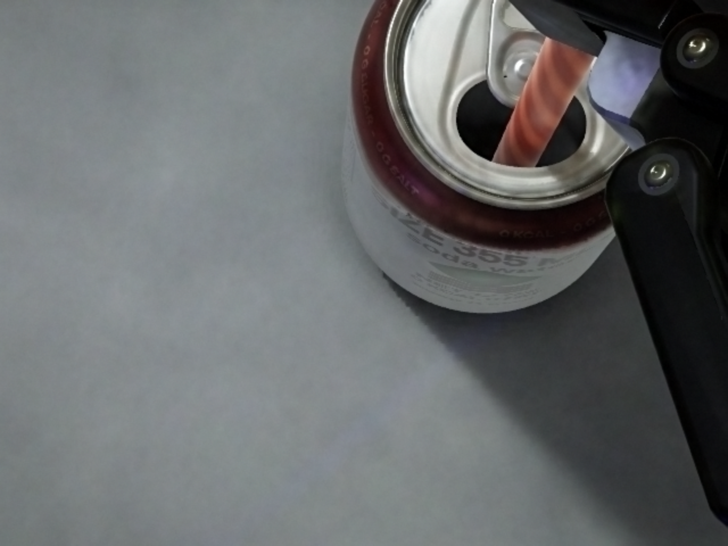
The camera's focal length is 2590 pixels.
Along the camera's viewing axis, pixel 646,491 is 60.2 cm out.
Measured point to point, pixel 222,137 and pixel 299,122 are 1.9 cm apart.
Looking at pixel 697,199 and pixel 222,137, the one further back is pixel 222,137.
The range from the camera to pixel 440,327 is 60.6 cm.
